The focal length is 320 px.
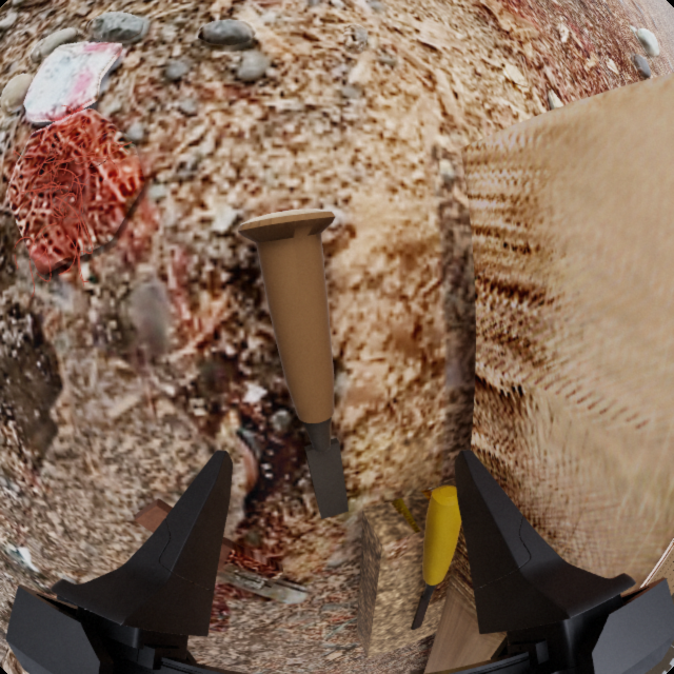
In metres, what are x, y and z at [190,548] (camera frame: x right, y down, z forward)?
(-0.044, 0.063, 0.076)

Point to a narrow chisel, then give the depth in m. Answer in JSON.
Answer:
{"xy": [439, 543], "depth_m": 0.195}

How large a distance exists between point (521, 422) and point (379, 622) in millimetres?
264

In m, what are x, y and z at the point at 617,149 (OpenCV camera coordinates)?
(0.106, -0.071, 0.075)

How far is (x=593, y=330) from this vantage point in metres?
0.11

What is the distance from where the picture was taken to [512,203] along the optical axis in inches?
5.51

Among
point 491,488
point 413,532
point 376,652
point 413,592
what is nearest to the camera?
point 491,488

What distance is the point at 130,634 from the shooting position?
4.7 cm

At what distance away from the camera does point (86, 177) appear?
13.7cm

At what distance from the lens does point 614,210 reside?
86 millimetres

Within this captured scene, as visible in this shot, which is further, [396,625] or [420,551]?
[396,625]

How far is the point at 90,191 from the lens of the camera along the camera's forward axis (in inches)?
5.55

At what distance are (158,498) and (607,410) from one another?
11.26 inches

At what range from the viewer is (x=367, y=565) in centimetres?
24.7

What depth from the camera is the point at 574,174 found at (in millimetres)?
99

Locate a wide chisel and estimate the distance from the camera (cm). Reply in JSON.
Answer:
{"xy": [304, 351], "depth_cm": 17.6}

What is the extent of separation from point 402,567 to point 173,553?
0.23 meters

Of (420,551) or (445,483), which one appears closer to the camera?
(420,551)

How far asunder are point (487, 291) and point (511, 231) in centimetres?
4.0
